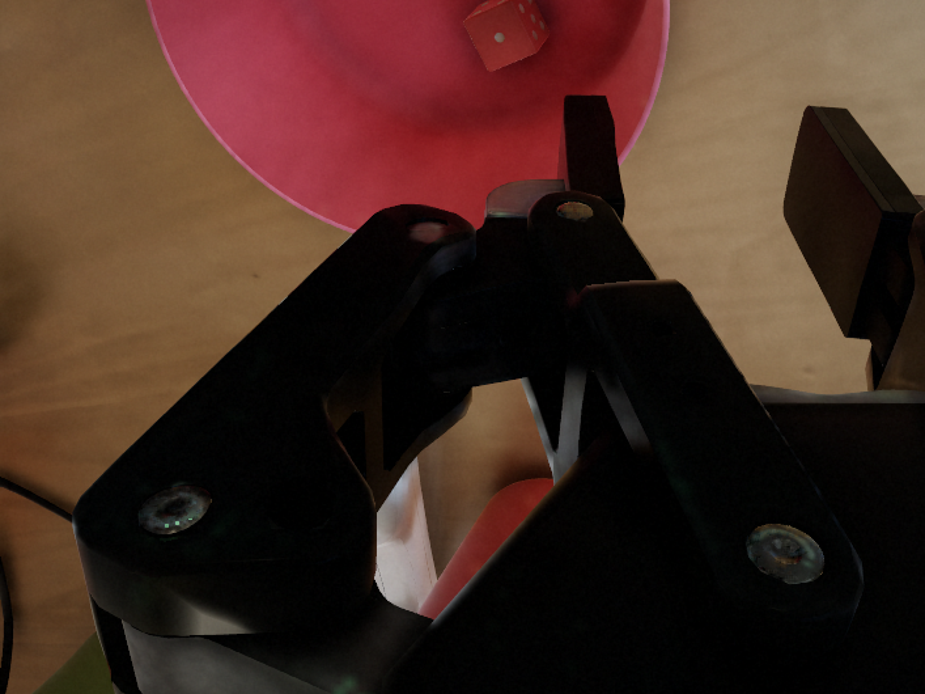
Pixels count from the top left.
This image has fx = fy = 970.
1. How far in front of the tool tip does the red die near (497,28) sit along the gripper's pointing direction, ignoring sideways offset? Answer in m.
0.074 metres forward.
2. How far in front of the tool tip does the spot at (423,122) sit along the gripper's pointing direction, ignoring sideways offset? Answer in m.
0.090 metres forward.
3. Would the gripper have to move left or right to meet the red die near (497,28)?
It's left for the red die near (497,28).
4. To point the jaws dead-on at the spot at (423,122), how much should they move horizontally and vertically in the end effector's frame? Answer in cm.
Go 5.5 centimetres left and 3.7 centimetres down.
